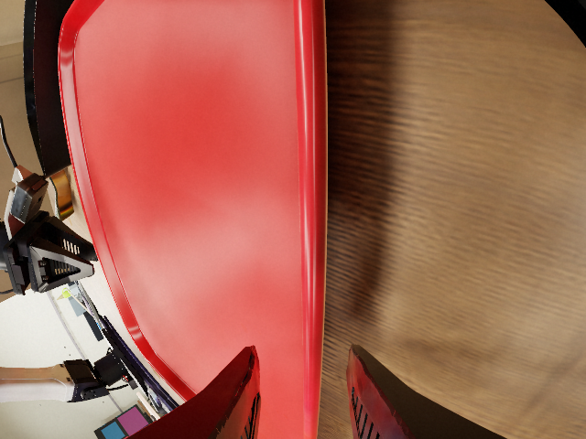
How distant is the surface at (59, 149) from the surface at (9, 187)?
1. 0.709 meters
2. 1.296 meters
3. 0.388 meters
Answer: 1
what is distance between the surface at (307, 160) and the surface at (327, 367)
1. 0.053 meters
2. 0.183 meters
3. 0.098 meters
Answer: 3
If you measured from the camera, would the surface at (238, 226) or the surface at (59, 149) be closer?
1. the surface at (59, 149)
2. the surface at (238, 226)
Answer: 2
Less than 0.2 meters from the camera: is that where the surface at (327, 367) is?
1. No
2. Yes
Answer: 2
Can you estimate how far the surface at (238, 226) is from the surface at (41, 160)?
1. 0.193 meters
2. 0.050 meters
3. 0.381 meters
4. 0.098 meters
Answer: 3
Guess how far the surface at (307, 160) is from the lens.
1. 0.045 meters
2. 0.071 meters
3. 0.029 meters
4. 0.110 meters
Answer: 2
